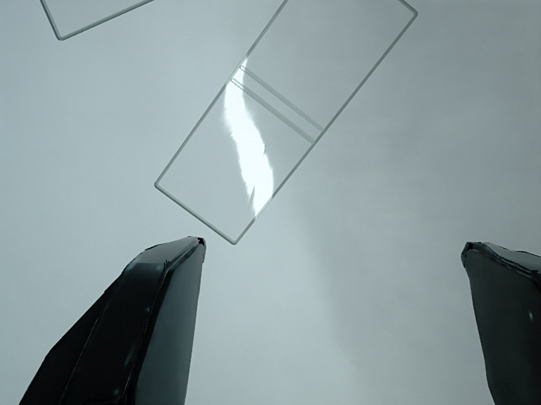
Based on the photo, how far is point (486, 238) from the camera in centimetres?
20.2

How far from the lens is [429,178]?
198 mm

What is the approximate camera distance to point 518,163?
7.61 inches

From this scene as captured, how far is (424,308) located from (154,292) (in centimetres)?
16.3

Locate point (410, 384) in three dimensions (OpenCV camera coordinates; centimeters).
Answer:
(6.0, 7.8, 22.1)

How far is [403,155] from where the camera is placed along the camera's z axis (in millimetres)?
196

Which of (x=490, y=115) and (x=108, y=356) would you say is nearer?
(x=108, y=356)

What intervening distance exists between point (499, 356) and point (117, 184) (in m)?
0.161

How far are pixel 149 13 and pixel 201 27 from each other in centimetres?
2.0

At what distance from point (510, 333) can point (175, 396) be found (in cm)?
5.4

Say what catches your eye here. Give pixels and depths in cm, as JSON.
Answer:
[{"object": "long clear divider", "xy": [251, 163], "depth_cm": 19.7}]

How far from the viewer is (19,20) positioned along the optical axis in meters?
0.196

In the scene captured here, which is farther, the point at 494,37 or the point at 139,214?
the point at 139,214

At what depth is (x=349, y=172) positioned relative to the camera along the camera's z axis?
0.655 ft

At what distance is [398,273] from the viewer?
20.8 centimetres

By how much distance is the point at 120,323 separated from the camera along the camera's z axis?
2.63 inches

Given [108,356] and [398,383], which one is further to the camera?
[398,383]

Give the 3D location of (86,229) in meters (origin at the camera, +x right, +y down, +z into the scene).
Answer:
(-0.077, 0.011, 0.215)
